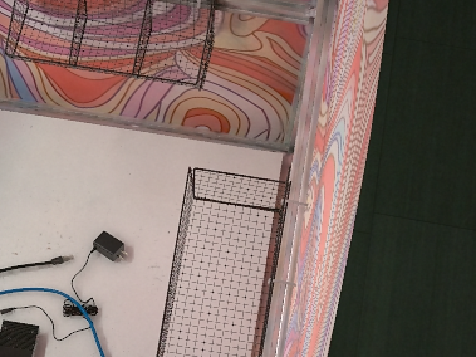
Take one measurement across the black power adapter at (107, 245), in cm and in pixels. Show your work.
Physical span ≈ 6.8 cm
Endpoints: (94, 240), (127, 254)
Apparent span = √((127 − 94)² + (254 − 240)²) = 36 px
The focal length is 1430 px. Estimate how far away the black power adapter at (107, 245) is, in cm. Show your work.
Distance = focal length × physical span / apparent span = 1430 × 6.8 / 36 = 270.1 cm
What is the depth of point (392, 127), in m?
3.805
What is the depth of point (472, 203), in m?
3.683
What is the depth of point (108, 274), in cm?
264.5
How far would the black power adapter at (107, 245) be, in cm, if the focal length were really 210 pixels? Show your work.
Distance = focal length × physical span / apparent span = 210 × 6.8 / 36 = 39.7 cm
